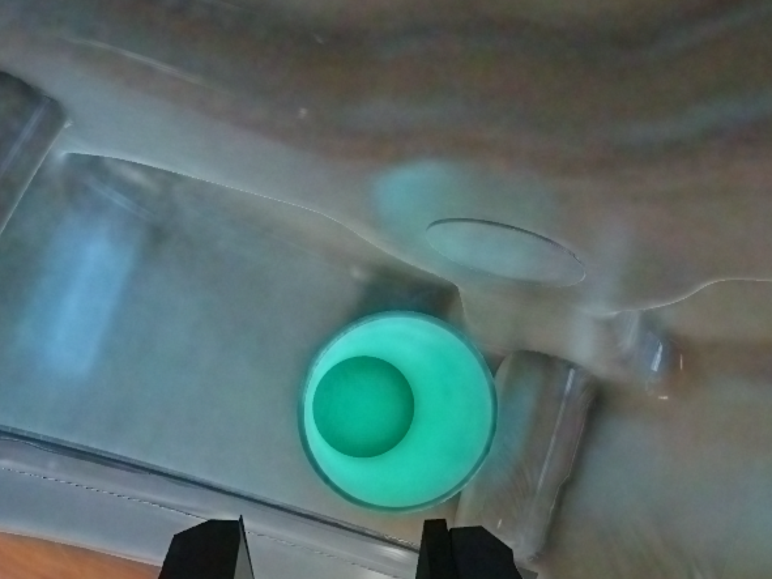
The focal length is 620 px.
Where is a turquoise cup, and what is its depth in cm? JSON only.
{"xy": [434, 426], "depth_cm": 18.0}
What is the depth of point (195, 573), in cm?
8.7
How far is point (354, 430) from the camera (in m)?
0.202
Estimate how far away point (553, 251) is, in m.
0.095
